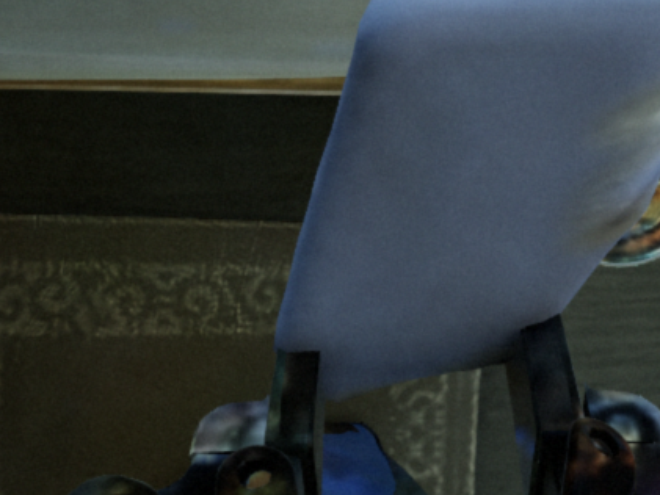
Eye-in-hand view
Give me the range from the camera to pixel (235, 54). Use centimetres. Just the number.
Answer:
28.0
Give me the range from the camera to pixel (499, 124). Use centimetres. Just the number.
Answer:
10.5
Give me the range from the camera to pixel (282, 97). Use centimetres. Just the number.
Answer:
132.5
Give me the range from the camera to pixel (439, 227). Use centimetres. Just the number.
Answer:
11.9
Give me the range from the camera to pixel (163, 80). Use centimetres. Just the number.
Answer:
38.3
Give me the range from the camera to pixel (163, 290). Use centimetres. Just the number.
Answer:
133.1
